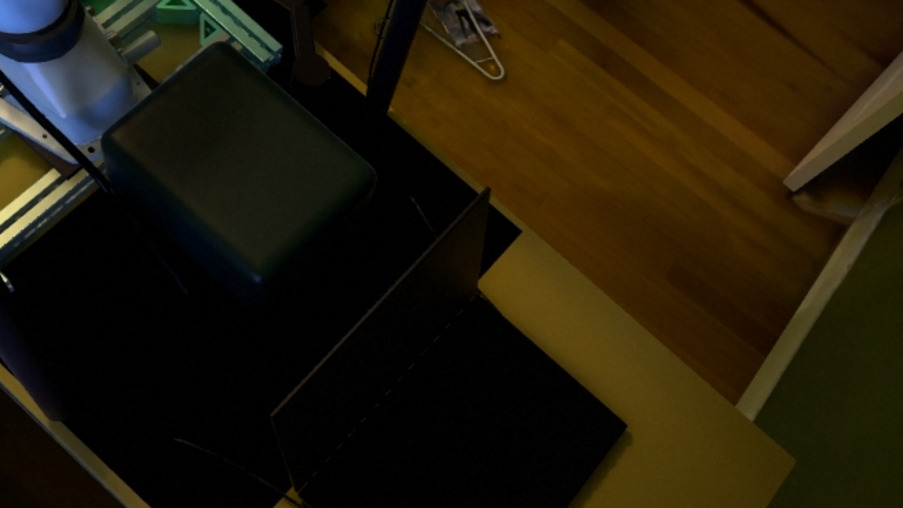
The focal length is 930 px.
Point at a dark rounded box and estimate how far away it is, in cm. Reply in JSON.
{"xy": [237, 147], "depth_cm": 108.3}
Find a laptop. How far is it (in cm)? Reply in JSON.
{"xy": [496, 486], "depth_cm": 110.6}
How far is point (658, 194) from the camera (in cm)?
216.8
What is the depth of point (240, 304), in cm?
114.7
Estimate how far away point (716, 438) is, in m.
1.195
